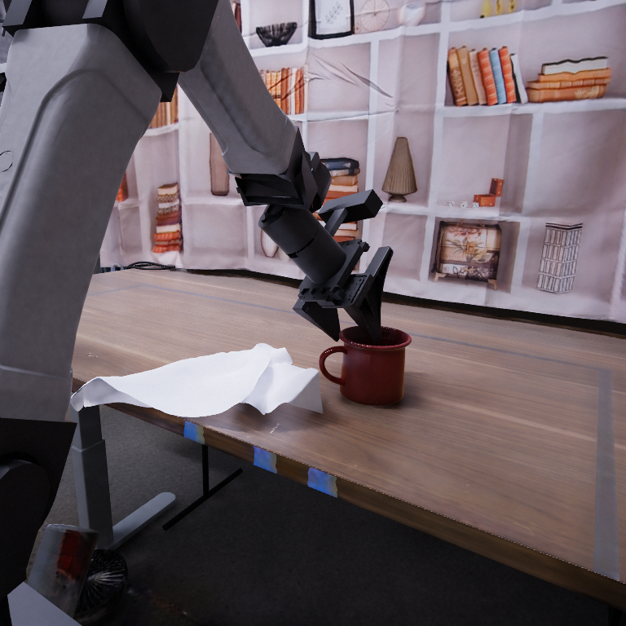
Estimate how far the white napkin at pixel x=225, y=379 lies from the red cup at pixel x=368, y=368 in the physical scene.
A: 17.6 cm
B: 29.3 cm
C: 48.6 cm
A: 17.6 cm

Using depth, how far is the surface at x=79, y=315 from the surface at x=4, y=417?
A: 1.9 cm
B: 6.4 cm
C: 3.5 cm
B: 6.4 cm

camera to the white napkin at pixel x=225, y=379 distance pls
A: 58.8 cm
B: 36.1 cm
A: 58.8 cm

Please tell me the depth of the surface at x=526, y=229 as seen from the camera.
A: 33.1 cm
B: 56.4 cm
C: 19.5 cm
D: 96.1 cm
D: 96.1 cm

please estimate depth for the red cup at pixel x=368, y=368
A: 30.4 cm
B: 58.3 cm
B: 58.3 cm

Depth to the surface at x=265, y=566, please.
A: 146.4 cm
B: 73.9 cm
A: 146.4 cm

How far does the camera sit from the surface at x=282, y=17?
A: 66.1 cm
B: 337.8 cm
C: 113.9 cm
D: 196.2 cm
C: 113.9 cm

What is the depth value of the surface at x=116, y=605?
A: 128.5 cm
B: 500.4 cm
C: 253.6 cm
A: 128.5 cm

